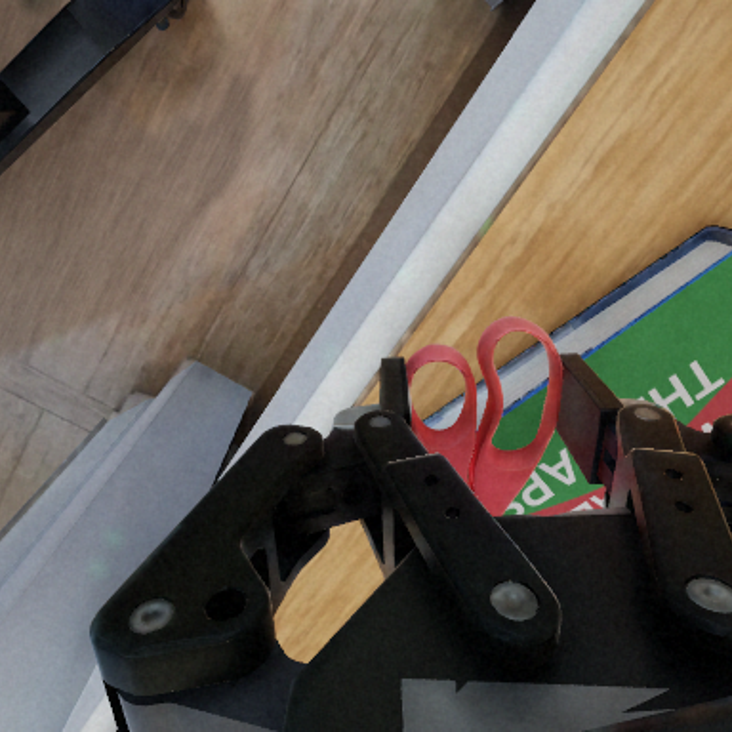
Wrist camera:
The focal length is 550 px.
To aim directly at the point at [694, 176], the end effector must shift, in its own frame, up.
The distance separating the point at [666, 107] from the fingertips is 0.13 meters.
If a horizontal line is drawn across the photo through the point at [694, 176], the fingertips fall below it.
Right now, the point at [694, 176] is 0.12 meters from the gripper tips.
